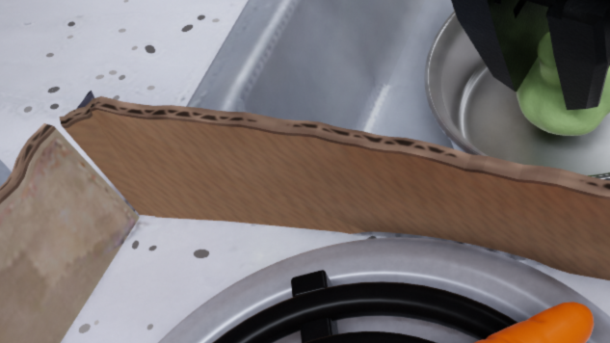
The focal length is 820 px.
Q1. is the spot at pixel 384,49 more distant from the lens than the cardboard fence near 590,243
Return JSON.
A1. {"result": true}

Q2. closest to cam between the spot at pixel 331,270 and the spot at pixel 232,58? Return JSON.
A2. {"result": "spot at pixel 331,270"}

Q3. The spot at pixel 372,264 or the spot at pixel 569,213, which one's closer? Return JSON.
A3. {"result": "spot at pixel 569,213"}

